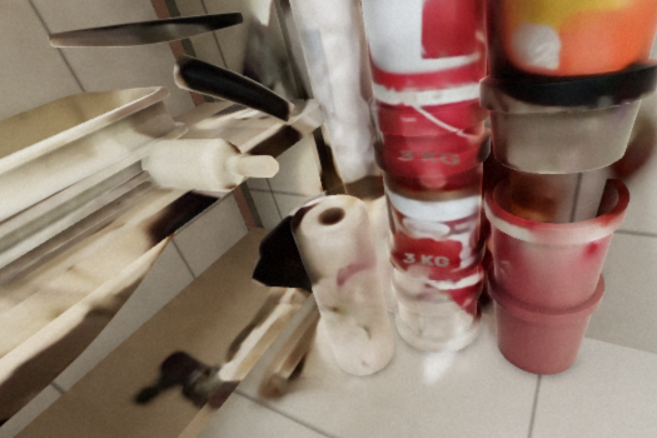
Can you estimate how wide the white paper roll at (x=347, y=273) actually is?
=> Somewhere near 12.5 cm.
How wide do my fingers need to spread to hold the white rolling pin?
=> Just about 5.8 cm.
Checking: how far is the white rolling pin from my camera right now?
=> Estimated at 41.3 cm.
